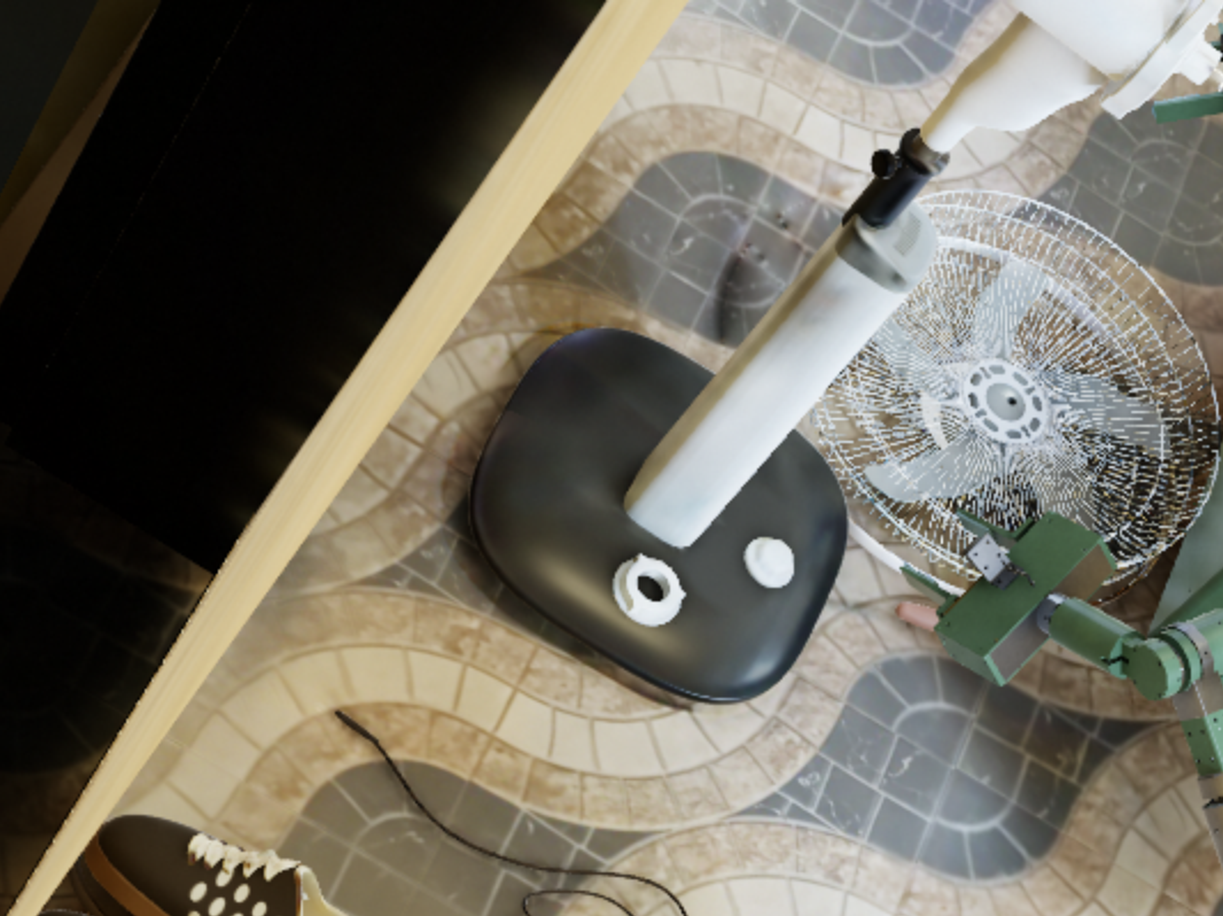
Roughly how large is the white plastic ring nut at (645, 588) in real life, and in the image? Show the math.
Actual size ≈ 6.7 cm
Edges: (622, 565), (674, 617)
Apparent size = √((674 - 622)² + (617 - 565)²) = 74 px
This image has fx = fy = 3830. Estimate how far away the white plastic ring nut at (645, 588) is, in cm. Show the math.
Depth = focal length × actual size / apparent size = 3830 × 6.7 / 74 = 346.8 cm
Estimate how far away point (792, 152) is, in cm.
386.1
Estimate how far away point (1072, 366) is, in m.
3.877
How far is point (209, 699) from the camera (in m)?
3.269
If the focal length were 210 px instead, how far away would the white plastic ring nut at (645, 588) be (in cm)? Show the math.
Depth = focal length × actual size / apparent size = 210 × 6.7 / 74 = 19.0 cm
